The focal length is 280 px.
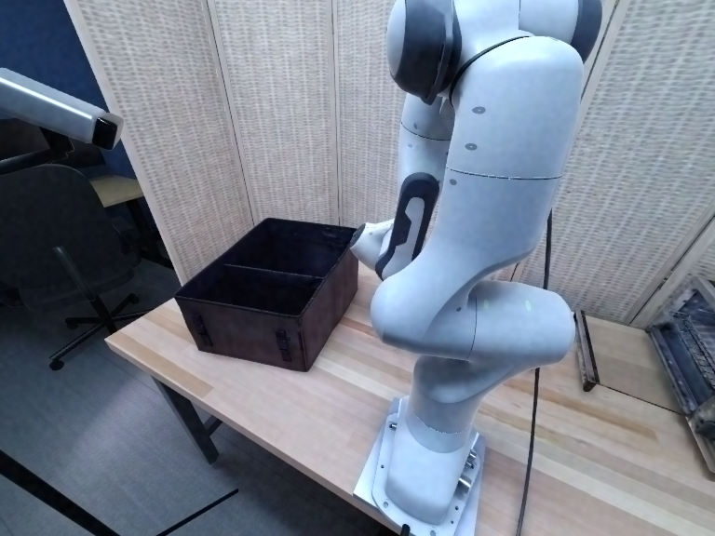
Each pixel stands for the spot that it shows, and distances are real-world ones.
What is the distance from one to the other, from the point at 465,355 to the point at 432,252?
0.136 m

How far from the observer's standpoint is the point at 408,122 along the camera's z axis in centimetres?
43.5

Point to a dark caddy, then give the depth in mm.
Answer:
(303, 281), 780 mm

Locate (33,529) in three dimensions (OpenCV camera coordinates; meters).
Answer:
(-1.212, 0.979, 1.064)

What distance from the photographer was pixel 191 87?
2.957 ft

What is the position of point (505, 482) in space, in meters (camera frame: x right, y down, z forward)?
(0.276, 0.399, 0.529)

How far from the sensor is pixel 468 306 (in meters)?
0.338

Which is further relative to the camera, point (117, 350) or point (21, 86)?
point (117, 350)

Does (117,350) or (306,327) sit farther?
(117,350)

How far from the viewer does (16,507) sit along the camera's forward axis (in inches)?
44.07

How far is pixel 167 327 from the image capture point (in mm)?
864

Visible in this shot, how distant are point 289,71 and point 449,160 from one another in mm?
995

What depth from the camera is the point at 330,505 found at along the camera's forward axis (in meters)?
1.126

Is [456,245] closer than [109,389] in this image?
Yes

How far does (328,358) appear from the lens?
766 millimetres

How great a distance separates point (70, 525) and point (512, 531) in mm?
1565

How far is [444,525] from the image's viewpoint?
1.494 ft

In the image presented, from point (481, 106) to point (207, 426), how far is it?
142.4 centimetres
